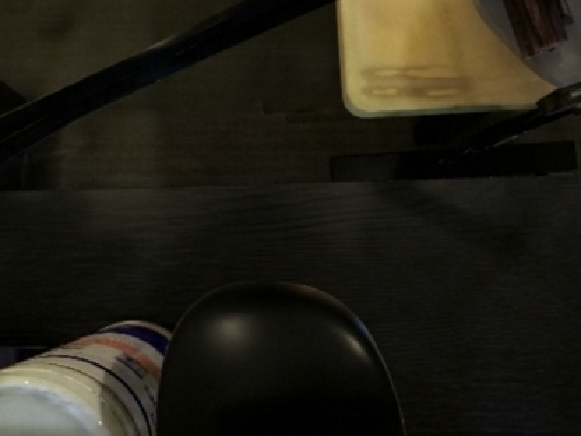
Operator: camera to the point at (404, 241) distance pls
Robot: 17 inches.
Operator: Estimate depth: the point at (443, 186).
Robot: 17 inches.
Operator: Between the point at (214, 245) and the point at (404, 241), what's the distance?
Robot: 7 inches.
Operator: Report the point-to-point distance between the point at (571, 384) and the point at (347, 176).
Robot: 28 inches.
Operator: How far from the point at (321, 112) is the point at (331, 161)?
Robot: 7 inches.
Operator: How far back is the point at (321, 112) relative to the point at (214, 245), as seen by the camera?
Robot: 30 inches.
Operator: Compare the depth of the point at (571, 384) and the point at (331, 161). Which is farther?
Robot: The point at (331, 161).
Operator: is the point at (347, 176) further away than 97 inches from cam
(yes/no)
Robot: No.
